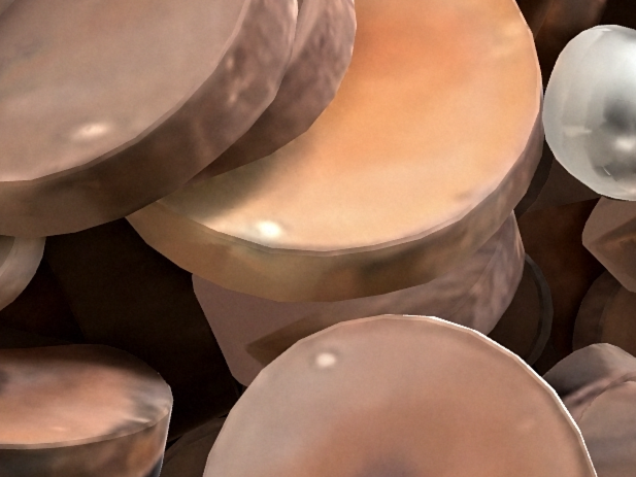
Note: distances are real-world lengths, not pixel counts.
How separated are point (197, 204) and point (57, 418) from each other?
0.048 meters

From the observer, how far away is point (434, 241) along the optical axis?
50.5cm

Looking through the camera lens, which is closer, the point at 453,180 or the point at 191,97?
the point at 191,97

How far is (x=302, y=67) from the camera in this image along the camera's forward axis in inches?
19.67

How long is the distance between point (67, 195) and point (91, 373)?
0.165ft

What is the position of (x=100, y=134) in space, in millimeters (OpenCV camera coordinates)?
(-37, -18, 471)

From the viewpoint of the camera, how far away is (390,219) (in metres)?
0.504

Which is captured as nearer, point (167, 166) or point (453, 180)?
point (167, 166)

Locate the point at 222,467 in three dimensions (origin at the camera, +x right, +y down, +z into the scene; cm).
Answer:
(-1.8, 4.2, 50.3)

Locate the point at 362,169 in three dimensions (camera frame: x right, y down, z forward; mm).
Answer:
(8, -13, 513)

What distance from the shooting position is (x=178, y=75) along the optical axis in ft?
1.550

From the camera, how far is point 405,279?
1.671ft

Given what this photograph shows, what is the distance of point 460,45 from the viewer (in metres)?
0.533

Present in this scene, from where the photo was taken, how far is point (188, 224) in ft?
1.659

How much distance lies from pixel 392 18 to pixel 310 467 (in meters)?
0.094

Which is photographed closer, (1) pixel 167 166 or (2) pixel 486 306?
(1) pixel 167 166

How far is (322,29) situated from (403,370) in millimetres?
64

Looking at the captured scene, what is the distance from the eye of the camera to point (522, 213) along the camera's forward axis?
22.99 inches

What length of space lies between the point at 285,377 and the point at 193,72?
2.50 inches

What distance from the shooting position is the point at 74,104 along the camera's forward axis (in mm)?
476

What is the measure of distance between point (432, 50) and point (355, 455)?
0.275ft
